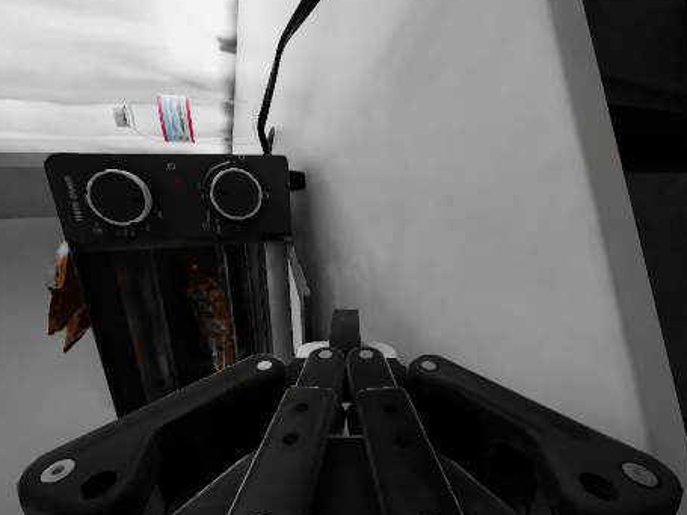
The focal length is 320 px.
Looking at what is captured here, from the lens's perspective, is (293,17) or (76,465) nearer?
(76,465)

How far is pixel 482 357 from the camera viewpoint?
12.6cm

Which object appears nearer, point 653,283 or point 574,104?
point 574,104

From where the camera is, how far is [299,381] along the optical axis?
84 millimetres

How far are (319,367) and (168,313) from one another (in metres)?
0.47

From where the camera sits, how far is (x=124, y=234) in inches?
10.93

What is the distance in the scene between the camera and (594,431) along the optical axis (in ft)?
0.22

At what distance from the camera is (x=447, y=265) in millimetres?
142

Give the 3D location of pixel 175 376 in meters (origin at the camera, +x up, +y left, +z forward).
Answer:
(-0.163, 0.222, 0.411)

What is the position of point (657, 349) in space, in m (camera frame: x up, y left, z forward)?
(-0.026, -0.084, 0.083)

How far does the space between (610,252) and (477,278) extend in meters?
0.05

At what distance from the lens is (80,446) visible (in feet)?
0.20

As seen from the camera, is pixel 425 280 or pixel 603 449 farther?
pixel 425 280

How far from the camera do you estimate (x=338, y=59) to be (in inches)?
9.09

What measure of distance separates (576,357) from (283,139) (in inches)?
14.80

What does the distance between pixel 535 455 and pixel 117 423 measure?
0.09m

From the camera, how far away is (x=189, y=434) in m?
0.07
